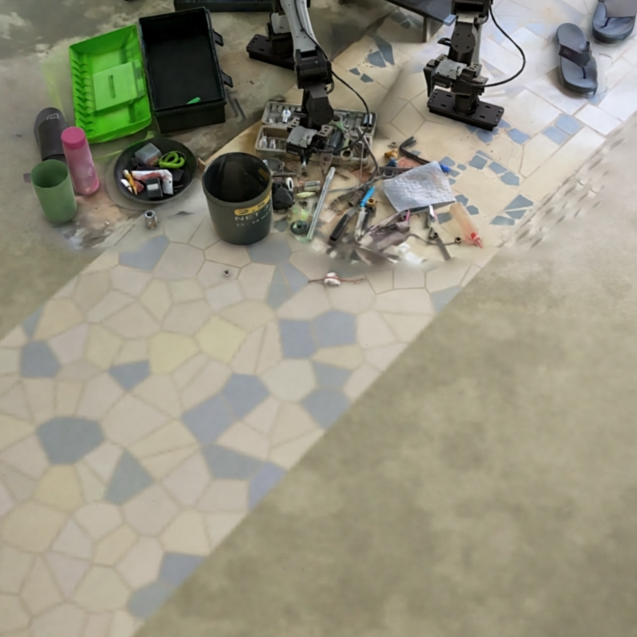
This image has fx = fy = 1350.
Between the blue-grey sandal located at (624, 2) and the spot at (245, 546), what's the distance in m?
Answer:
1.94
What is the depth value of the black organizer box located at (181, 61) in m?
Answer:
3.76
For the spot at (129, 327) and the blue-grey sandal located at (624, 2), whose distance to the camera is larger?
Answer:
blue-grey sandal located at (624, 2)
From this vantage point, how far off is the dark bucket located at (229, 200) in m?
Answer:
3.44
